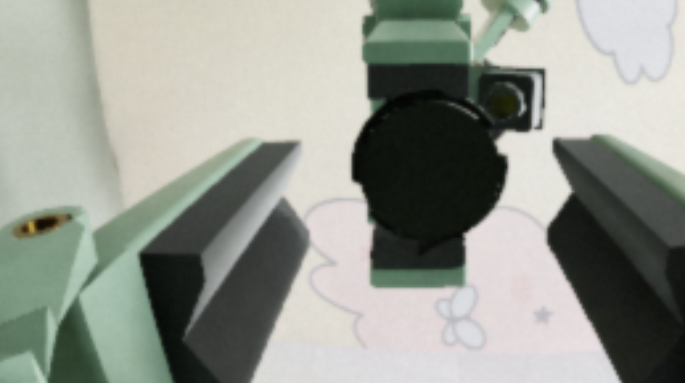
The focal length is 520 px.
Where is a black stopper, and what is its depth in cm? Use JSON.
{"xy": [429, 146], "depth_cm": 10.9}
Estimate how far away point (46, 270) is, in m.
0.033
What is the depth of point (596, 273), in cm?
7.6
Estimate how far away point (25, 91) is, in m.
0.381
